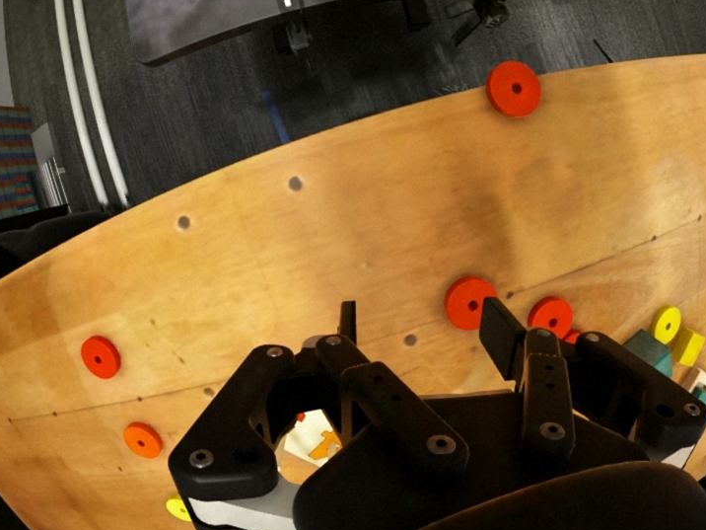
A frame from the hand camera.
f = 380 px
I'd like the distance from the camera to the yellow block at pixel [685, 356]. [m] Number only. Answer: 0.260
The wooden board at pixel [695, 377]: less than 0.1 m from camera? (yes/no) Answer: no
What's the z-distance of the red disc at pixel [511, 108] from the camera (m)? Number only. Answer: 0.211
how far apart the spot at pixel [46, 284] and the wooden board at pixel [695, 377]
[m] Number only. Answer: 0.627
